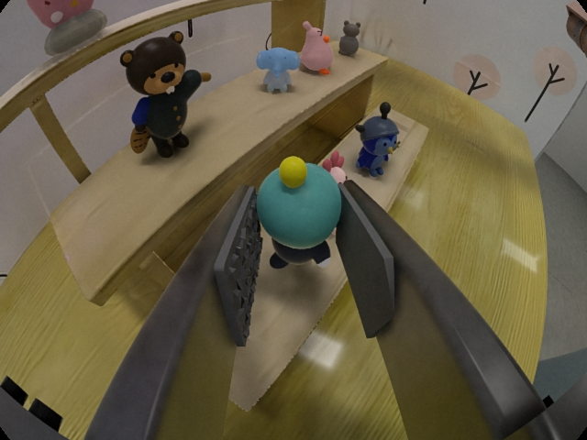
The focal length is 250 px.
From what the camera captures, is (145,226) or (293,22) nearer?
(145,226)

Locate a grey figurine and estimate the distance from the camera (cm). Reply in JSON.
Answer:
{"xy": [346, 44], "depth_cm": 17.7}

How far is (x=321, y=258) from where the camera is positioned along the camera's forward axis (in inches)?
3.78

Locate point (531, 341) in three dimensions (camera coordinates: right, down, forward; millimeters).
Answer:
(242, 124, 145)

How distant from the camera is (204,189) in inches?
3.84

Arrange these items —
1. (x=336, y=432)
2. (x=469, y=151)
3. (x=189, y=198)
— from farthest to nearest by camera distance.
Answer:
1. (x=469, y=151)
2. (x=336, y=432)
3. (x=189, y=198)

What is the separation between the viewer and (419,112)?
336 mm

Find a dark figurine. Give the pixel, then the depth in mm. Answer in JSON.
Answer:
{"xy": [159, 115], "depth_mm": 85}

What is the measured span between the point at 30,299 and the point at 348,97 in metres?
0.409

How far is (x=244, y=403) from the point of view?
0.316 ft

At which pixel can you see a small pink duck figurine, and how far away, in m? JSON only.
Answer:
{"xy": [317, 45], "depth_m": 0.143}

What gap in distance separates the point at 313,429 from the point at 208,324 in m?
0.153

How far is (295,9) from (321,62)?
0.346 ft

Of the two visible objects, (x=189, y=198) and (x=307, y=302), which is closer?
(x=189, y=198)

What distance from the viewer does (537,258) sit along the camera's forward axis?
0.650 ft

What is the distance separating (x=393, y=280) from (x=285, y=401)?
0.477 ft

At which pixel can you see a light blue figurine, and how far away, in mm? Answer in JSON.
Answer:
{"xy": [274, 66], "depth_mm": 124}

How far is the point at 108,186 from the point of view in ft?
0.310

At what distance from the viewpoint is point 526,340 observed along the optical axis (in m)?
0.147

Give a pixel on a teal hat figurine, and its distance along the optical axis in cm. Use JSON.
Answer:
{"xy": [307, 224], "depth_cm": 7.3}

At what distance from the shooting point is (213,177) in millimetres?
99

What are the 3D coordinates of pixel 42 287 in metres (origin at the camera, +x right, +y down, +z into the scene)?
(-0.262, 0.070, 0.156)
